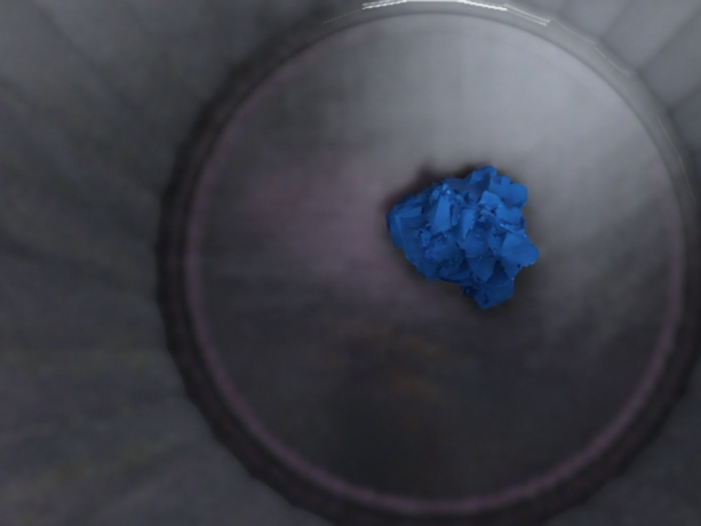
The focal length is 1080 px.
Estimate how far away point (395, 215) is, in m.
0.36
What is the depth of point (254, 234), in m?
0.38
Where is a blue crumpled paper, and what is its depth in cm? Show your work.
Pixel: (484, 210)
Endpoints: (430, 281), (503, 176)
Apparent size = sqrt((503 - 430)^2 + (281 - 176)^2) = 128 px
Actual size: about 4.4 cm
Distance = focal length * actual size / apparent size = 1080 * 4.4 / 128 = 37.1 cm
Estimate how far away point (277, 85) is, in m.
0.38
